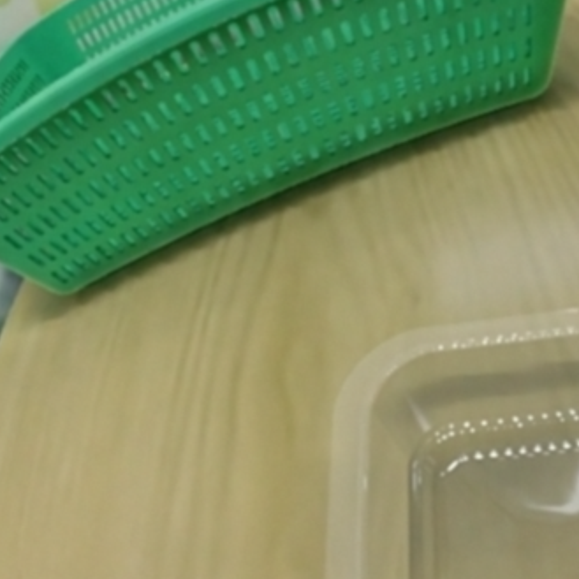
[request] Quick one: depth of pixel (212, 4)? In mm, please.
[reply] 149 mm from the camera.
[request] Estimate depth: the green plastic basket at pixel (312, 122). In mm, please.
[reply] Looks like 213 mm.
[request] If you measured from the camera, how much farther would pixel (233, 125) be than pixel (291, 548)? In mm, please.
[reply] About 60 mm further away.
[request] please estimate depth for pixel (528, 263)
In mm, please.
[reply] 173 mm, roughly.
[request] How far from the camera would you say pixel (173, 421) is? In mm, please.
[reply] It's 194 mm away.
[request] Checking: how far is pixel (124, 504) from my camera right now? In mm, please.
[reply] I'd say 180 mm.
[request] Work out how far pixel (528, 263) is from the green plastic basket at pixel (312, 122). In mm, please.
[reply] About 104 mm, straight-line.
